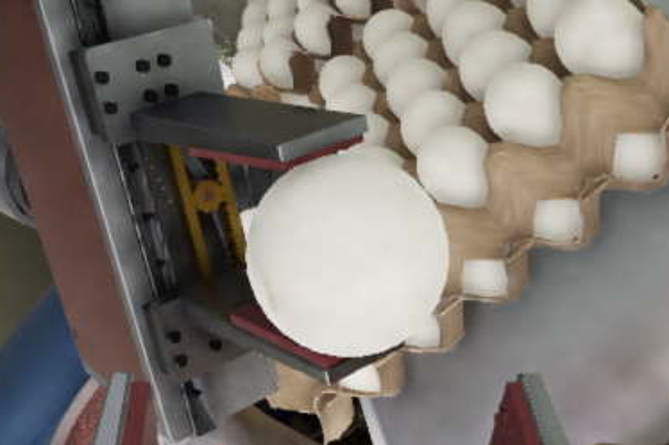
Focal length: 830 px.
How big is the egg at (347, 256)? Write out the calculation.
True size ≈ 4.0 cm
Edge pixels: (347, 153), (347, 356)
Apparent size = 356 - 153 = 203 px
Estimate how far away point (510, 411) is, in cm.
13.1
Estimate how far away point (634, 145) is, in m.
0.410
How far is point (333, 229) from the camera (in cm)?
14.9
